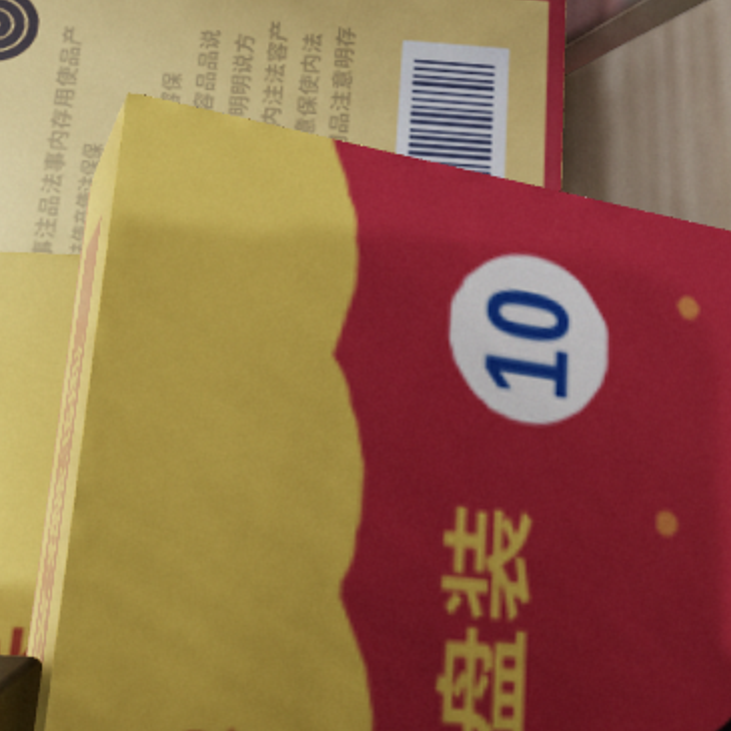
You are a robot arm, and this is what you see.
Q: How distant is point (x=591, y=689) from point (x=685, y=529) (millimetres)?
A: Roughly 20 mm
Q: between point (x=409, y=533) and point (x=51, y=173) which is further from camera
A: Point (x=51, y=173)
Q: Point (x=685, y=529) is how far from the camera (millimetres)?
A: Roughly 127 mm
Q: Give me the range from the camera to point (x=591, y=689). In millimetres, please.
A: Roughly 119 mm
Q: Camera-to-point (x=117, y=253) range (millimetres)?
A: Roughly 114 mm
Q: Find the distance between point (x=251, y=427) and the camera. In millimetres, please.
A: Roughly 114 mm
